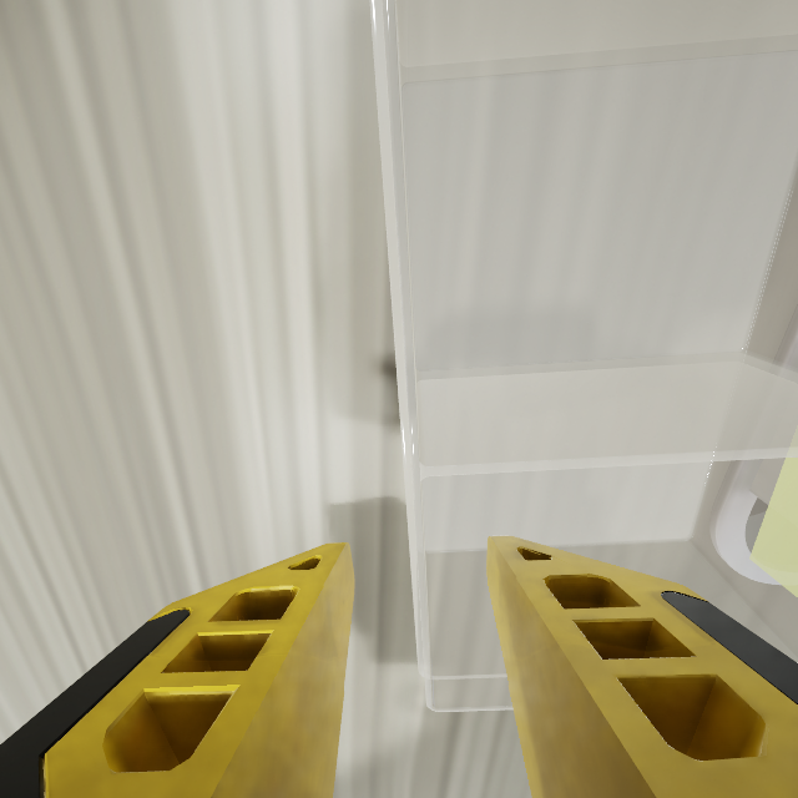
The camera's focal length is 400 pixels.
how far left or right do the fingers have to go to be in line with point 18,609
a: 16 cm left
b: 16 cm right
a: 16 cm left
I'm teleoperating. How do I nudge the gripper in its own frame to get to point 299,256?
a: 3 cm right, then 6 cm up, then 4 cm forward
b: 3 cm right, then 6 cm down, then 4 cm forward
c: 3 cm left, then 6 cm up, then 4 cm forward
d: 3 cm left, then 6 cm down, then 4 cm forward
c: 3 cm left, then 6 cm up, then 4 cm forward
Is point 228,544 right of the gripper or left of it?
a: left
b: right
a: left
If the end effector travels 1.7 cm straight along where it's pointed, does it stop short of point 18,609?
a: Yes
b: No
a: Yes
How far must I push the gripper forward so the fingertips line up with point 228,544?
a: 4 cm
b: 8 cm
a: 4 cm
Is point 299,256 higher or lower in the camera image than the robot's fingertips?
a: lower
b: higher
b: higher
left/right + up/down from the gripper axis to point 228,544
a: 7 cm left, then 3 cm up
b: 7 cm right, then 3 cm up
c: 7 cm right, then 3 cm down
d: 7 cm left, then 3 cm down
d: 7 cm left, then 3 cm down
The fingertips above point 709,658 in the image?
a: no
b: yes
b: yes
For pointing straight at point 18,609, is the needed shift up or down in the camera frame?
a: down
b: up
a: down
